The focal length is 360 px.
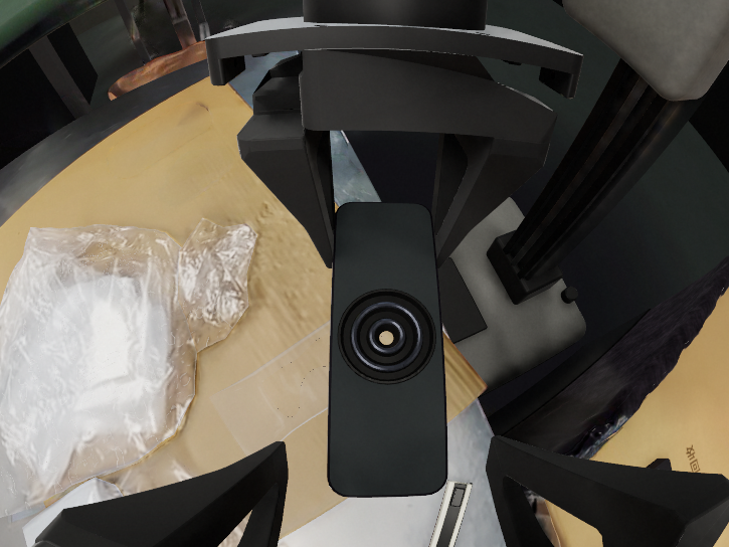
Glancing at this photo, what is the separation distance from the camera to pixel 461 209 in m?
0.12

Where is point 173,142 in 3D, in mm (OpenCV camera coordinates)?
(-242, -167, 390)

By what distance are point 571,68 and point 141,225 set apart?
0.40 metres

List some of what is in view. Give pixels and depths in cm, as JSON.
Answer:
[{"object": "trimming knife", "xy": [450, 500], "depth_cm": 23.5}, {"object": "open box", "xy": [644, 354], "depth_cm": 43.1}]

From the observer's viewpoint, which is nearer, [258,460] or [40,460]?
[258,460]

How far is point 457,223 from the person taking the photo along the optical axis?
124 mm

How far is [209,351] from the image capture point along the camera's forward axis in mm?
286

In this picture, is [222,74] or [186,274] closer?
[222,74]

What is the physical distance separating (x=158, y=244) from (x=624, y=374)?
24.74 inches

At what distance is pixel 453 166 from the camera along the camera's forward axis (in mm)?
144

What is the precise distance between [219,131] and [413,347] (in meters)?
0.38

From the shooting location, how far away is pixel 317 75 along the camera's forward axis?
77 millimetres

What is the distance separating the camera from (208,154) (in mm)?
378

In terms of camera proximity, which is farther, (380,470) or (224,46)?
(380,470)

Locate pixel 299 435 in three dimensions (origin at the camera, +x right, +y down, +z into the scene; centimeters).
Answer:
(-5.1, 12.8, 25.9)

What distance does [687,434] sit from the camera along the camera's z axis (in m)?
0.34

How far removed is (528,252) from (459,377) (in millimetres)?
540

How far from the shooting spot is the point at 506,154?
0.09m
